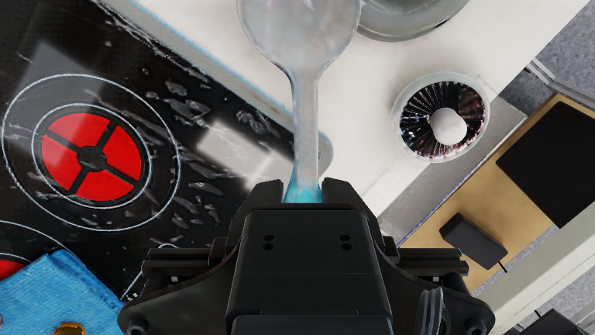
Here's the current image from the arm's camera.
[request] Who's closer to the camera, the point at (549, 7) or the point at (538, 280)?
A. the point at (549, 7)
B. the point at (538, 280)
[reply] A. the point at (549, 7)
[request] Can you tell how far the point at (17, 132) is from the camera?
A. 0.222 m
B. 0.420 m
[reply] A. 0.222 m
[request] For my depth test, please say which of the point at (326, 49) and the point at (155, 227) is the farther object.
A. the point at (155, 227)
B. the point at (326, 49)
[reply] A. the point at (155, 227)
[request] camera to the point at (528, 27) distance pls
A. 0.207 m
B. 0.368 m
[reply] A. 0.207 m
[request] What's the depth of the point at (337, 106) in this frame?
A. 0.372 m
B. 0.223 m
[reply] B. 0.223 m
